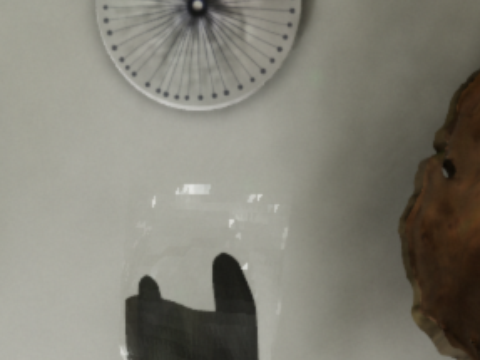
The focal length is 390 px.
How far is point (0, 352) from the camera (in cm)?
21.5
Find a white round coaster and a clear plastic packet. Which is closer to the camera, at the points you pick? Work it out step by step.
White round coaster: pixel (224, 27), depth ≈ 19.5 cm
Clear plastic packet: pixel (208, 315), depth ≈ 11.9 cm
Depths: 11.9 < 19.5
Closer: clear plastic packet
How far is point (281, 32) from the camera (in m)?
0.195
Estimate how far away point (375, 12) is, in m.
0.202
